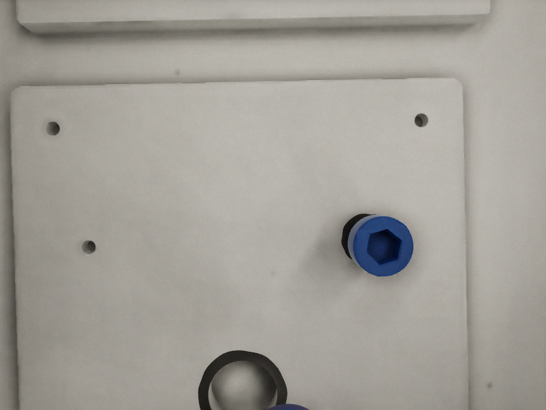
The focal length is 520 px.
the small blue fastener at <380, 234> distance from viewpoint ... 114 millimetres
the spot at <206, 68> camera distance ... 136 millimetres
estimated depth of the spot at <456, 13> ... 128 millimetres
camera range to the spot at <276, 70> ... 136 millimetres
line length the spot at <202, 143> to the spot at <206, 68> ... 22 millimetres
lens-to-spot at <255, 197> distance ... 128 millimetres
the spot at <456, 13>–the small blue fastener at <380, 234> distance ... 59 millimetres
